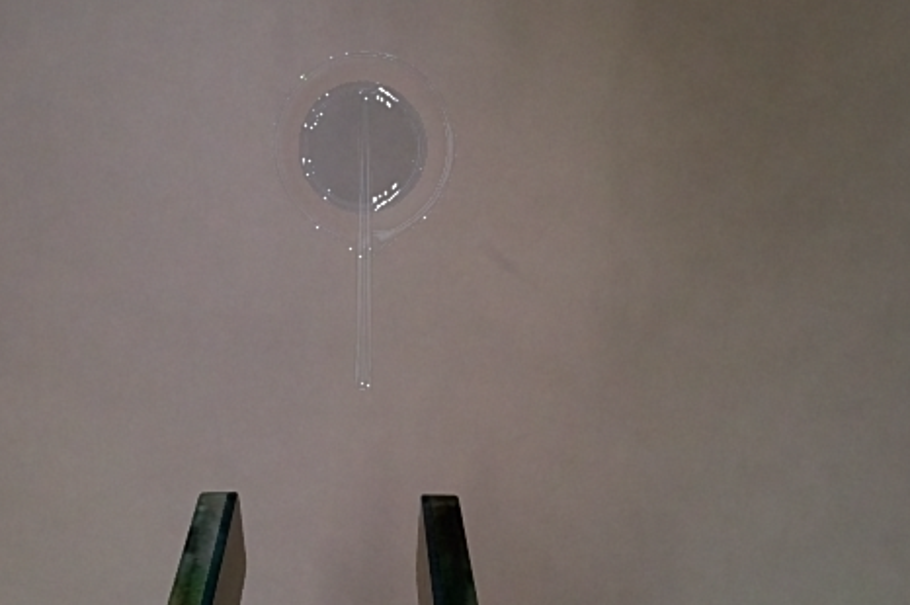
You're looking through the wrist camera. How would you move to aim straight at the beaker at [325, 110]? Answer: Left by 1 cm, up by 4 cm
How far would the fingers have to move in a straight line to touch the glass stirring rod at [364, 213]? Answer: Roughly 12 cm
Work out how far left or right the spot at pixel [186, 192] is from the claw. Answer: Left by 7 cm
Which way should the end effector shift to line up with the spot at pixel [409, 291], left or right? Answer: Right
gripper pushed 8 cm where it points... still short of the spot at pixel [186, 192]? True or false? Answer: True
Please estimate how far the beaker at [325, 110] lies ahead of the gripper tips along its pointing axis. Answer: Roughly 16 cm
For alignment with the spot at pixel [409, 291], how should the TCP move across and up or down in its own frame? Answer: Right by 3 cm, down by 4 cm
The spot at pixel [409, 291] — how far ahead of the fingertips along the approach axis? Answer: Roughly 17 cm
